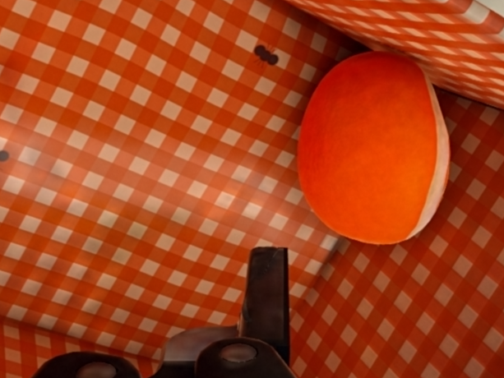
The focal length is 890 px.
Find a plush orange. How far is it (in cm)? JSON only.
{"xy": [389, 140], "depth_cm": 23.6}
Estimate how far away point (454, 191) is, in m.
0.275
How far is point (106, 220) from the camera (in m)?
0.277
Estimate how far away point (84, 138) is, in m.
0.263
